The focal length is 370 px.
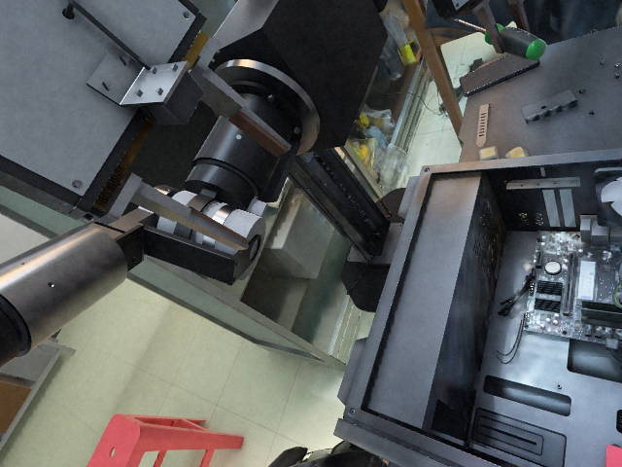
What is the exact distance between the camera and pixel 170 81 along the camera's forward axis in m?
0.18

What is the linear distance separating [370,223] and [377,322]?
80.5 cm

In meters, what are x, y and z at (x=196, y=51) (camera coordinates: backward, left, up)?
(-0.231, 0.071, 0.113)

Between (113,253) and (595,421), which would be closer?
(113,253)

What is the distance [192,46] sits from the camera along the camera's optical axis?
230mm

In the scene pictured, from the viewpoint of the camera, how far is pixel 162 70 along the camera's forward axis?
19.3 cm

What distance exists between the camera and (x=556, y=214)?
2.104 feet

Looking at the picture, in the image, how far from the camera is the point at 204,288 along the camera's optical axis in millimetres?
1003

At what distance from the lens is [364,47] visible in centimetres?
75.7

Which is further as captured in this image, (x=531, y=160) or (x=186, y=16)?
(x=531, y=160)

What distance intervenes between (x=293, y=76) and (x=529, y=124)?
0.51 m

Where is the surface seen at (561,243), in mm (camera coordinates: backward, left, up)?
(-576, -388, -16)

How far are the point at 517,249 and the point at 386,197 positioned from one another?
2.927 ft

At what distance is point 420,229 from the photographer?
1.771 ft

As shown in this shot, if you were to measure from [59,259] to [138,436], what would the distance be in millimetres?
1221

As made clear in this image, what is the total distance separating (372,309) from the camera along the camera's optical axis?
1255 millimetres

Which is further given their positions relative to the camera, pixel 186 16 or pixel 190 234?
pixel 190 234

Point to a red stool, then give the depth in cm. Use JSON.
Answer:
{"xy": [147, 433], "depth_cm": 134.0}
